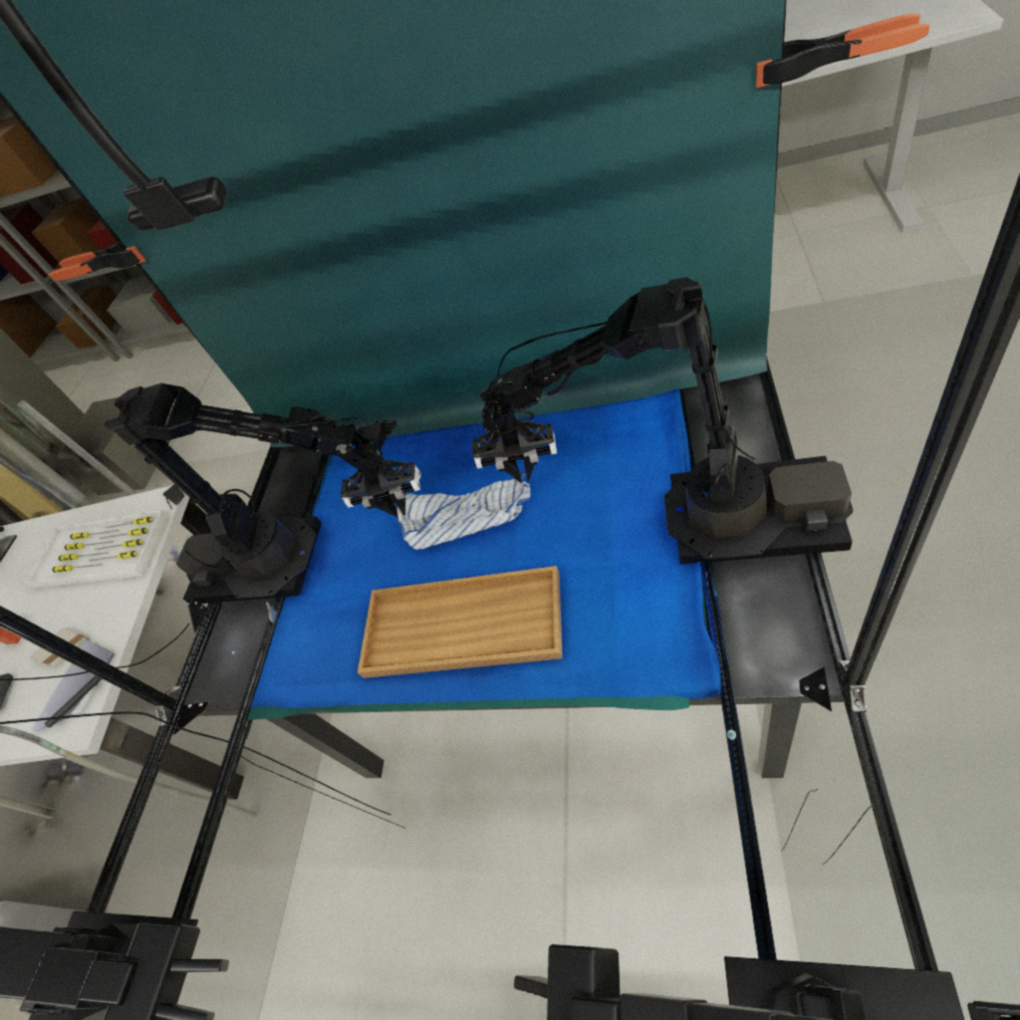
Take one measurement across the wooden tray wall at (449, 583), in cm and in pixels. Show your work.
Physical size ≈ 36.9 cm
Opposite edges: (371, 593), (557, 570)
Apparent size = sqrt((557 - 371)^2 + (593 - 570)^2) = 187 px
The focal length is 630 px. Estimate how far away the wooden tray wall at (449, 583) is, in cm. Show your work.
Distance from the camera = focal length * physical size / apparent size = 630 * 36.9 / 187 = 124.3 cm
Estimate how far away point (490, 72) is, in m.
0.946
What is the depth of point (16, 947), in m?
0.732
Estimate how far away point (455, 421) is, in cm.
148.5
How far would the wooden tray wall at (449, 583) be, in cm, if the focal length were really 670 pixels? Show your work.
Distance from the camera = focal length * physical size / apparent size = 670 * 36.9 / 187 = 132.2 cm
